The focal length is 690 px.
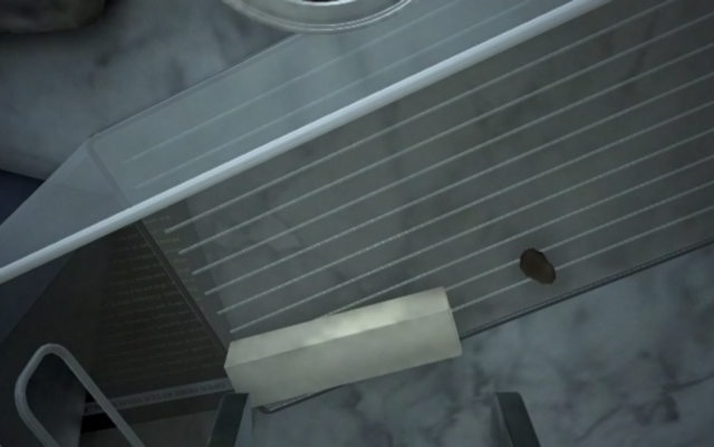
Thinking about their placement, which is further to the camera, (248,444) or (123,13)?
(123,13)

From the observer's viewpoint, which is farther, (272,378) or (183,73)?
(272,378)

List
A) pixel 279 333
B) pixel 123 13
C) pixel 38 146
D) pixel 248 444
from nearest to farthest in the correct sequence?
1. pixel 248 444
2. pixel 123 13
3. pixel 38 146
4. pixel 279 333

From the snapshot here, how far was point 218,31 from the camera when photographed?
246 mm

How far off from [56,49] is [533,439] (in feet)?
0.680

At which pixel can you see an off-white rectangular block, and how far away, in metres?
(346, 345), 0.277 metres

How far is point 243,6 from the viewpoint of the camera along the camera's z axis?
18.3 cm

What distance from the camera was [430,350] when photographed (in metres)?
0.278

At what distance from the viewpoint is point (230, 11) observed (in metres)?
0.243

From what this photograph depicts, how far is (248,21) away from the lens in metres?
0.245

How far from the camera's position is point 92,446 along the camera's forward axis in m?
0.327

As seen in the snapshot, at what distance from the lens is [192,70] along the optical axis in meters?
0.252

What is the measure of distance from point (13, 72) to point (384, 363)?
0.587 ft

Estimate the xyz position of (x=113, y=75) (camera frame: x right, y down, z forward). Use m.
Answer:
(-0.089, -0.054, 0.252)

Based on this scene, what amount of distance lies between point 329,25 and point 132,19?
94mm

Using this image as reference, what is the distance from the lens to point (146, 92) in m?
0.255

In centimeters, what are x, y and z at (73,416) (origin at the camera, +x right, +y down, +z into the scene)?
(-11.3, 7.7, 27.5)

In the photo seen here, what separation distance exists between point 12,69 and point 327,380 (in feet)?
0.553
